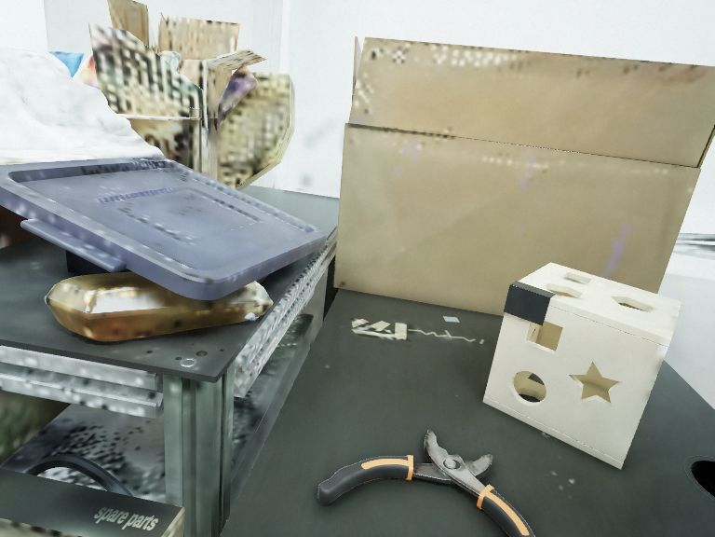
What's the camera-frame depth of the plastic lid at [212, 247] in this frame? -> About 45.6 cm
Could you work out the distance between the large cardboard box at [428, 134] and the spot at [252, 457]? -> About 53.3 cm
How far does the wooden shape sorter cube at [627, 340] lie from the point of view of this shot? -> About 40.4 cm
